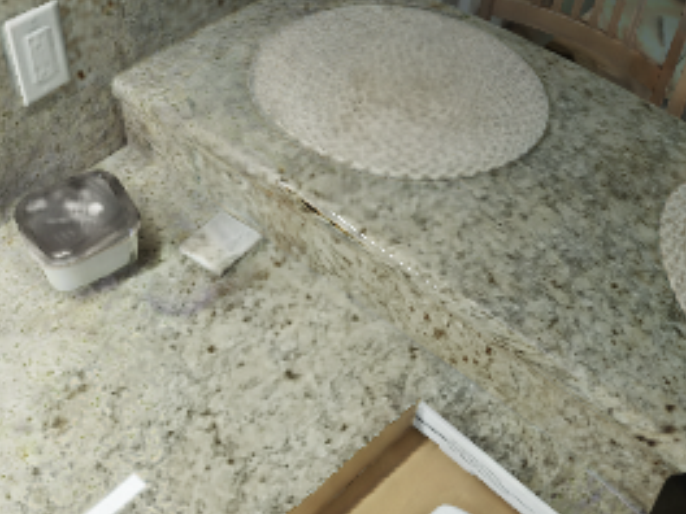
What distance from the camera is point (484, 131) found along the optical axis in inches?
34.79

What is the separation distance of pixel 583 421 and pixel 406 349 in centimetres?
21.2

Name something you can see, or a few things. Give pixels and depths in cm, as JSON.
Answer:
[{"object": "round placemat", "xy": [375, 71], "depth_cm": 95.2}, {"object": "lidded dish", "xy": [66, 229], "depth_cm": 80.2}, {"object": "chair", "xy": [617, 48], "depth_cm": 150.4}]

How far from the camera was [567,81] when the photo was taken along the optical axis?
98.7cm

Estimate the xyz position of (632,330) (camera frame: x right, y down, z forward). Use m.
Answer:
(0.290, 0.071, 0.700)

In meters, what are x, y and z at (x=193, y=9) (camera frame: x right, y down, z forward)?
(-0.200, -0.344, 0.967)

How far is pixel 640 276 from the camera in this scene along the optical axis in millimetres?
750

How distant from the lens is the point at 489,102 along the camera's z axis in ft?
3.04

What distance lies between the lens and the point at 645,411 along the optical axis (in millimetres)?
638

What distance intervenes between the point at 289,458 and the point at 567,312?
1.014 feet

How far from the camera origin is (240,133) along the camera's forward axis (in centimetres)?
85.4

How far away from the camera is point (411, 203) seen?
79.4 centimetres

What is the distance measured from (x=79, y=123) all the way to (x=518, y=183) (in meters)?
0.55

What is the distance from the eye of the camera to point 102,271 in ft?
2.71
